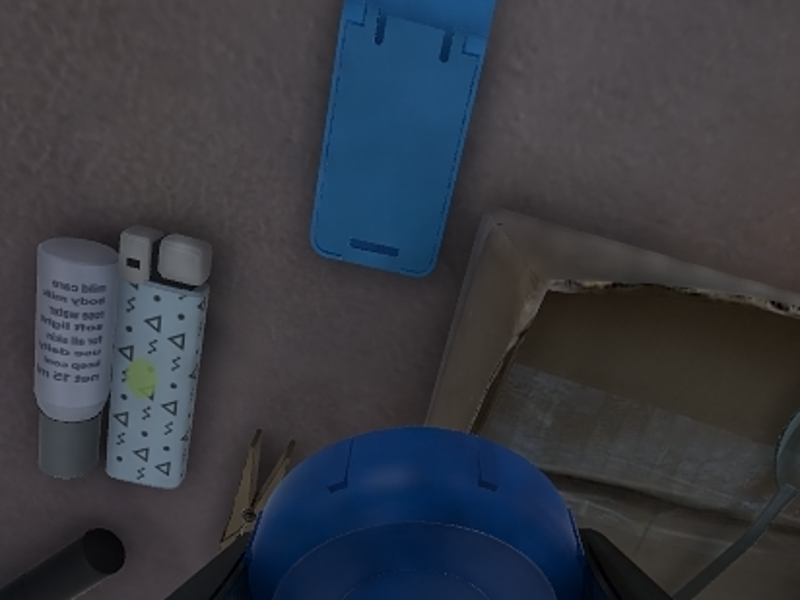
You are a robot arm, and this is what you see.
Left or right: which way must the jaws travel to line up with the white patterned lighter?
left
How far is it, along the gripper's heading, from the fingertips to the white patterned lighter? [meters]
0.093
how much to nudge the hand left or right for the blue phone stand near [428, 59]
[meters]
right 0.003
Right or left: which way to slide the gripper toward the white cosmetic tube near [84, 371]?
left
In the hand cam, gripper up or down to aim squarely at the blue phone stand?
up
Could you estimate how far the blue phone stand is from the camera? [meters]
0.155
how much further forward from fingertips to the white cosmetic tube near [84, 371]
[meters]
0.086
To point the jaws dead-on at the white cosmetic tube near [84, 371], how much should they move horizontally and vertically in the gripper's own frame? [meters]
left 0.096 / down 0.010
